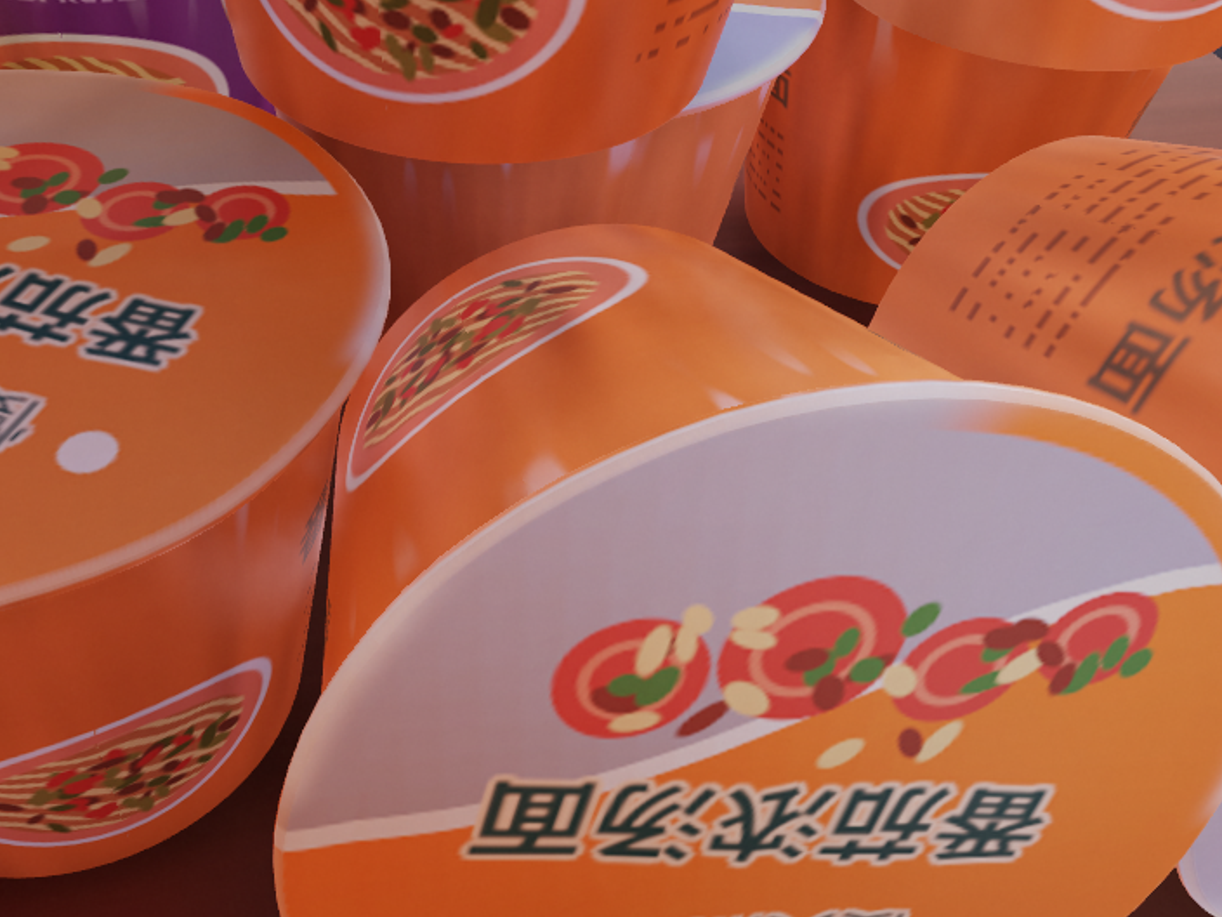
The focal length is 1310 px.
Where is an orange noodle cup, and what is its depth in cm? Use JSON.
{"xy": [804, 683], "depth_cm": 16.6}
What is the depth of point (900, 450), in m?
0.148
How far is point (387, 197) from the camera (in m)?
0.279
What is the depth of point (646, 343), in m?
0.181
